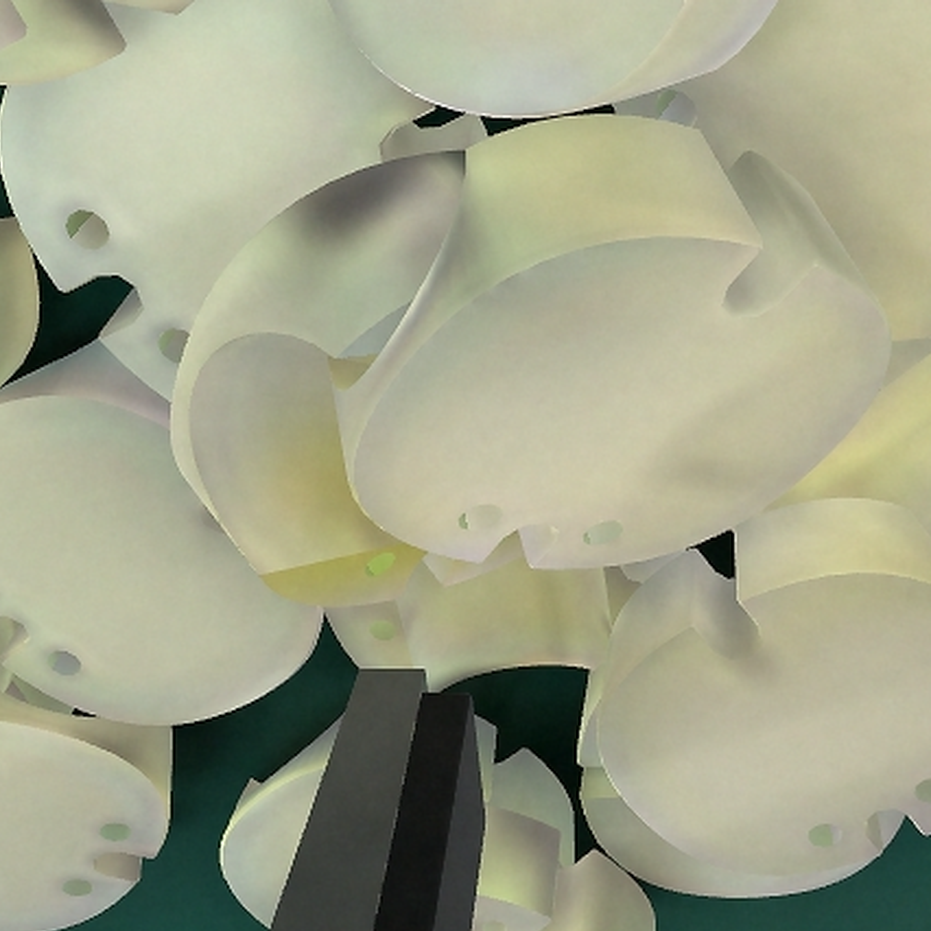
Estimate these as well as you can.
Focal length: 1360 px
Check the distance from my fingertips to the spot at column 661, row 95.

42 mm.

